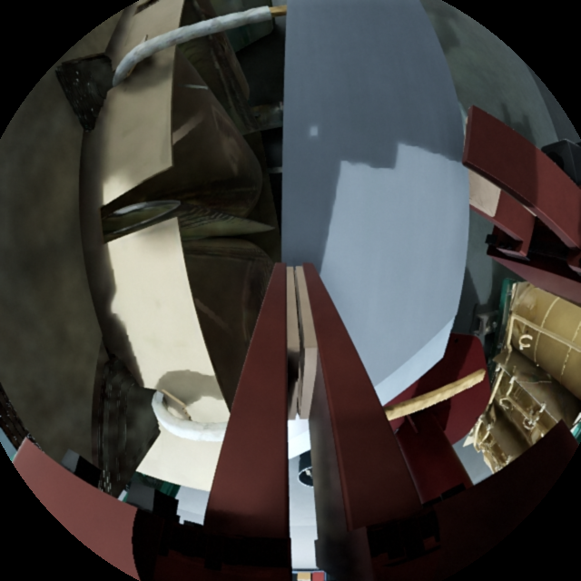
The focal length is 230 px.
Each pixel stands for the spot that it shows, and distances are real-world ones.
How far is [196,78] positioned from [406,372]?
0.931ft

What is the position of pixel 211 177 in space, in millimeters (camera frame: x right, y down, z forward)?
(-96, -137, 238)

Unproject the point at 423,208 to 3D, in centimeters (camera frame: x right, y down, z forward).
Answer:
(4.8, -3.0, 6.8)

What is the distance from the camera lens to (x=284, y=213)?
0.07 meters

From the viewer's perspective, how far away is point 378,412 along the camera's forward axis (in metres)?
0.02

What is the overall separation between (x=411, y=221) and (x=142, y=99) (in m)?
0.17

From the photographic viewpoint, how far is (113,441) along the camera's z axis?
0.09 metres

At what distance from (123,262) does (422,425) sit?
2.235ft

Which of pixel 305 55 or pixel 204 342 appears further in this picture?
pixel 204 342

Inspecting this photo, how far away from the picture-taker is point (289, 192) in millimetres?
69

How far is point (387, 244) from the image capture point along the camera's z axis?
0.238ft

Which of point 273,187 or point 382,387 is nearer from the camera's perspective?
point 382,387

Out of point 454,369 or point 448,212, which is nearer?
point 448,212

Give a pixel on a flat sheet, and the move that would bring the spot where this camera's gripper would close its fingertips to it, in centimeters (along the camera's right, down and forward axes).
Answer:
(399, 385), offset (5.0, 4.2, 1.6)

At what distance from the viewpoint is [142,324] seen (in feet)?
0.40

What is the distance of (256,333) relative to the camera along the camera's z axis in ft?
0.12

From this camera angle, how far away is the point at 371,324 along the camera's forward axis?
0.265 feet
